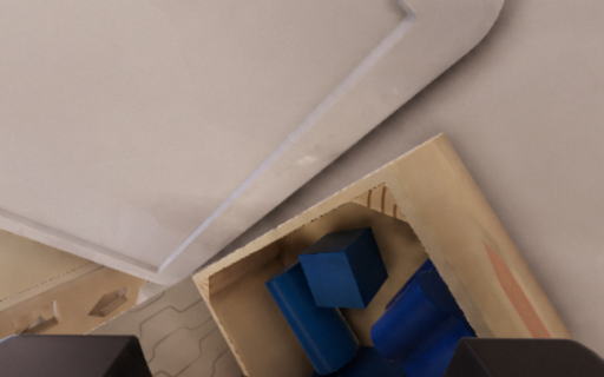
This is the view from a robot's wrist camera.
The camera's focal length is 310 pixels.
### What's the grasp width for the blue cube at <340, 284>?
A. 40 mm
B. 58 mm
A

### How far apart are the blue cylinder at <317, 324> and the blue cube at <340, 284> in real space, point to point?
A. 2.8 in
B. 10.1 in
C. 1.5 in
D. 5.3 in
C

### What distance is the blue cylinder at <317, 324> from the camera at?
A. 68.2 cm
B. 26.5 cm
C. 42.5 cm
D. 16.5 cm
D

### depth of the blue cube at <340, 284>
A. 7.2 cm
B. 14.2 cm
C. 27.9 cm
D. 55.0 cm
B

